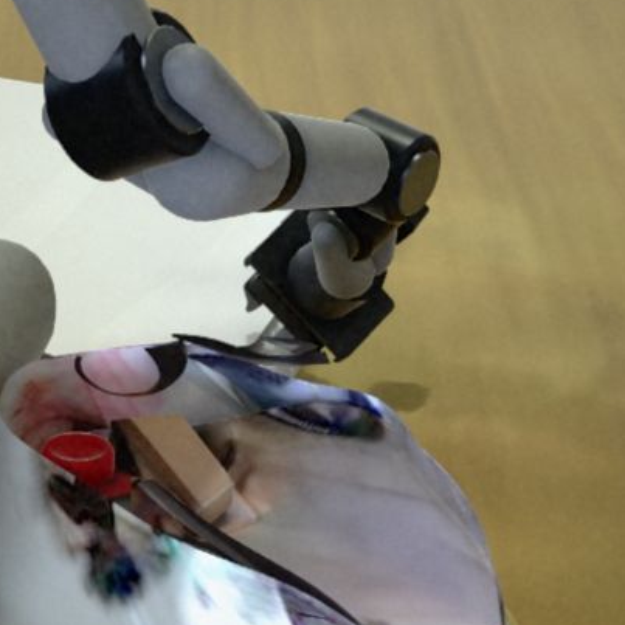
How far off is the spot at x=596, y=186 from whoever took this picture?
Estimated at 7.7 feet.
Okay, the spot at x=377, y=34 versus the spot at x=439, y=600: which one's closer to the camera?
the spot at x=439, y=600
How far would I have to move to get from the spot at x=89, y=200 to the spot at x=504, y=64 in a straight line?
approx 1.9 feet
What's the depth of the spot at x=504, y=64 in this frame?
Depth: 8.7 feet.
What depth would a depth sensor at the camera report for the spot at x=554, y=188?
The camera is 7.7 feet from the spot at x=554, y=188.
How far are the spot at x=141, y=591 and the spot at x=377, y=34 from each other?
~4.6 feet
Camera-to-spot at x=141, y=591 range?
I'd estimate 4.6 feet.
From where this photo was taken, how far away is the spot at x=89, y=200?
I'd estimate 7.3 feet.
